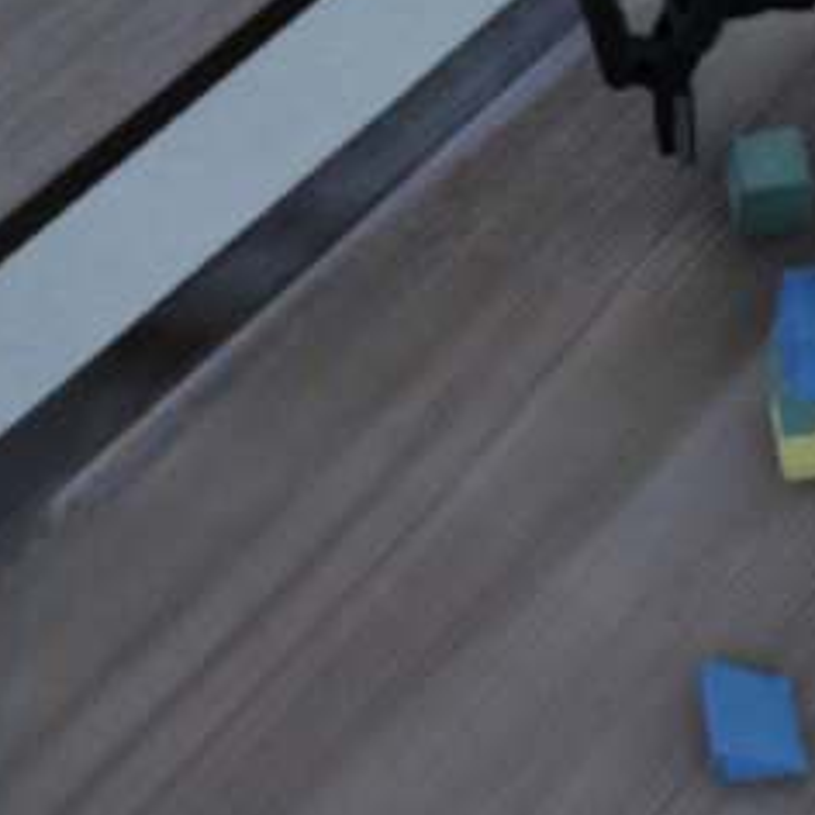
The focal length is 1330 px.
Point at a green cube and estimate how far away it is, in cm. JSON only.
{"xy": [782, 184], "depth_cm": 51.5}
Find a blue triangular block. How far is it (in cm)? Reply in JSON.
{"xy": [754, 720], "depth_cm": 40.7}
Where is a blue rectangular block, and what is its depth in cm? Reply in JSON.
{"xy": [813, 305], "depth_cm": 40.6}
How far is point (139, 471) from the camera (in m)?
0.501
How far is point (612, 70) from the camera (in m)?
0.469
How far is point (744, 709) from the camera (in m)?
0.406
